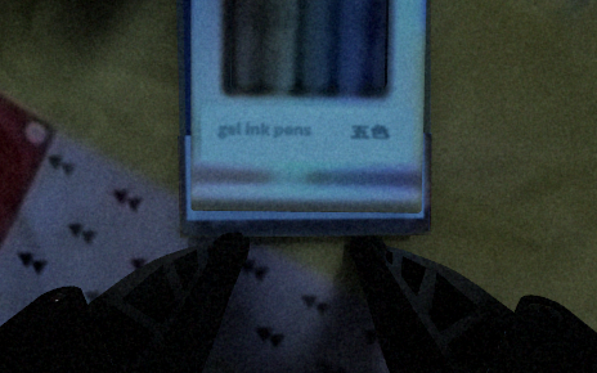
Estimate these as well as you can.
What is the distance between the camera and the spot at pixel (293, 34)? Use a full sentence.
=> From the lens, the spot at pixel (293, 34) is about 101 millimetres away.
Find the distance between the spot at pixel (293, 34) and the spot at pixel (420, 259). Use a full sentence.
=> Taking depth into account, the spot at pixel (293, 34) and the spot at pixel (420, 259) are 82 millimetres apart.
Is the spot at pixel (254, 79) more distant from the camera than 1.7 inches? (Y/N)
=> Y
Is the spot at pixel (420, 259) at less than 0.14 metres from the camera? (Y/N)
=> Y
